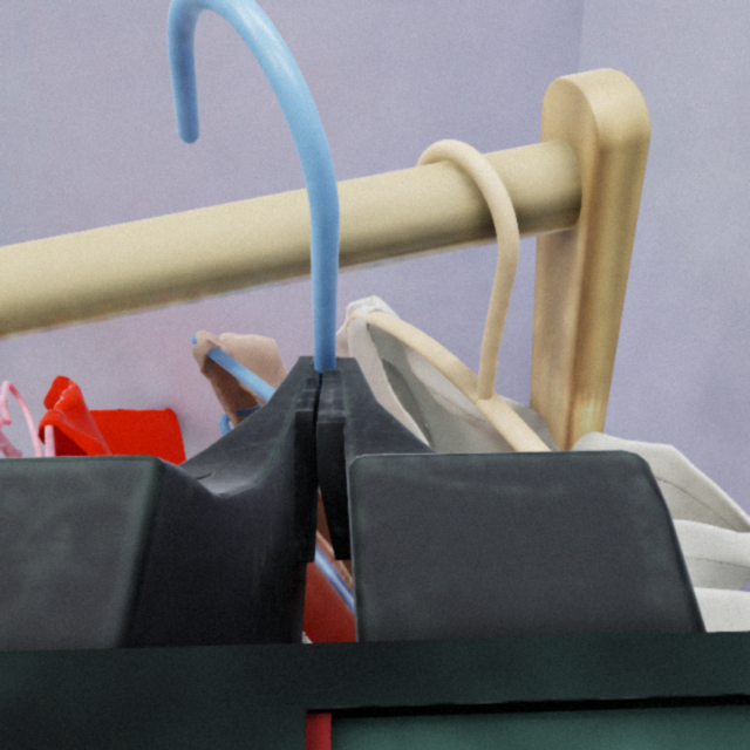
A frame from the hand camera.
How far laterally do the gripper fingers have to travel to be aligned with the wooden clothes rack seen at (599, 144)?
About 80 millimetres to the right.
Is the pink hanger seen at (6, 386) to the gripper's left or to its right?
From what I can see, left.
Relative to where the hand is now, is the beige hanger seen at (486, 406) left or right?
The beige hanger seen at (486, 406)? right.
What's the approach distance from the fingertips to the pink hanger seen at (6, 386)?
I'd say 136 millimetres.
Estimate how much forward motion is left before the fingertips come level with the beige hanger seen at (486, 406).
Approx. 32 millimetres.
